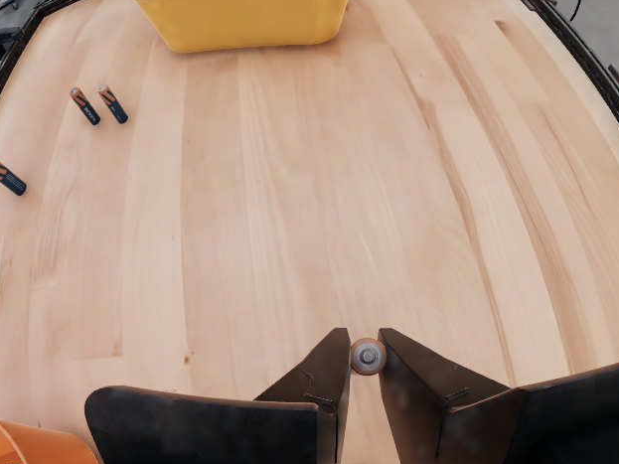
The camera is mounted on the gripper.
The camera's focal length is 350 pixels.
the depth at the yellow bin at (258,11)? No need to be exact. 10 inches
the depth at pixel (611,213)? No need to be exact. 8 inches
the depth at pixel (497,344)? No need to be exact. 7 inches
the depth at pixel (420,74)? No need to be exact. 11 inches
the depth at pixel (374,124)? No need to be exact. 10 inches
